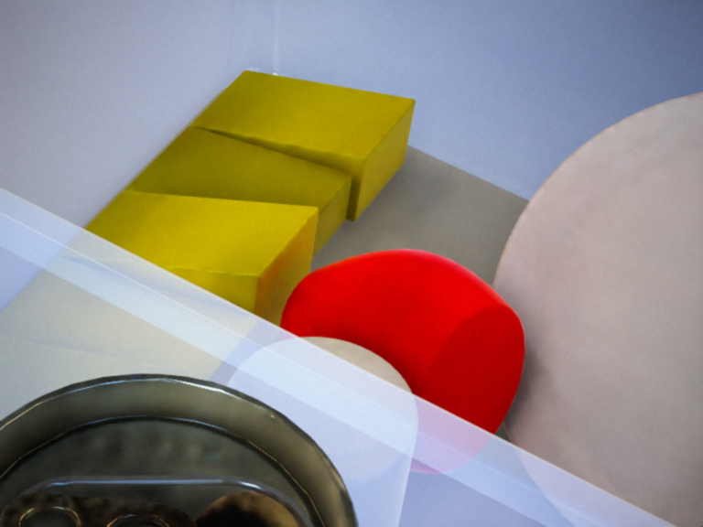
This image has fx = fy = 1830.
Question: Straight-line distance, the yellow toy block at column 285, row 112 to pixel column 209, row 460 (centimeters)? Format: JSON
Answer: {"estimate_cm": 21.6}

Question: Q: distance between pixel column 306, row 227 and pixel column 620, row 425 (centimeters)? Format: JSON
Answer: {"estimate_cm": 8.1}

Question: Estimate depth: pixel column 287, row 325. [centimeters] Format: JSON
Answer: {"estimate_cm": 39.0}

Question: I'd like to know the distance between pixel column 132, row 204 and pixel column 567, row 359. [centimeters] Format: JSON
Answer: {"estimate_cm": 10.8}

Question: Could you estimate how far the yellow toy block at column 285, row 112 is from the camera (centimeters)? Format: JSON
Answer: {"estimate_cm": 45.2}

